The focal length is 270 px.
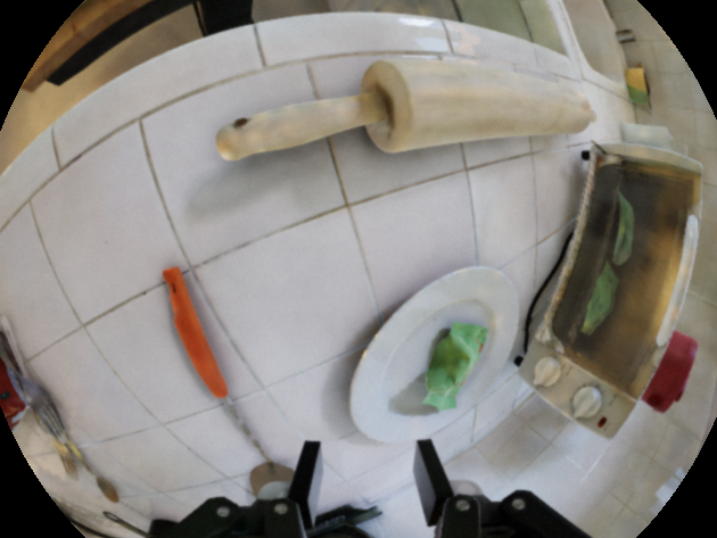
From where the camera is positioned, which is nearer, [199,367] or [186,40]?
[199,367]

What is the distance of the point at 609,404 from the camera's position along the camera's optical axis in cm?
18.1

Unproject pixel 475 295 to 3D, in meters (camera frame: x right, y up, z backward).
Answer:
(0.107, -0.024, -0.228)

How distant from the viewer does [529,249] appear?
0.274 meters

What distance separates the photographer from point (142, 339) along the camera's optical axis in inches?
5.61

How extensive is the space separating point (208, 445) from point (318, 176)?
0.259 metres

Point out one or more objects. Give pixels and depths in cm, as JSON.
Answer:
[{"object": "green packet", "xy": [446, 356], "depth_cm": 23.1}, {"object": "orange handled slotted spatula", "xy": [175, 282], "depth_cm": 13.6}, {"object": "white toaster oven", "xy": [624, 210], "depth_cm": 20.4}, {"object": "wooden rolling pin", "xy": [414, 98], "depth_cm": 10.9}]

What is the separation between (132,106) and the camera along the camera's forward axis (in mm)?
98

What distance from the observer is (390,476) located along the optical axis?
1.065 feet

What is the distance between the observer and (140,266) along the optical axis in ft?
0.430

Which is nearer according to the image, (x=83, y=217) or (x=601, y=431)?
(x=83, y=217)

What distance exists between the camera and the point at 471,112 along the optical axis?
12.5 centimetres

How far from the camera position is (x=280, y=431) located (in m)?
0.213

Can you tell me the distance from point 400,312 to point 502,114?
0.509 ft

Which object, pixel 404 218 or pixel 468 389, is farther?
pixel 468 389

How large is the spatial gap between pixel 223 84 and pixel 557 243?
412mm

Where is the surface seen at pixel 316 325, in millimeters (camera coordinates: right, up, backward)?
(-31, -42, -193)

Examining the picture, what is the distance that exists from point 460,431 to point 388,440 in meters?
0.194
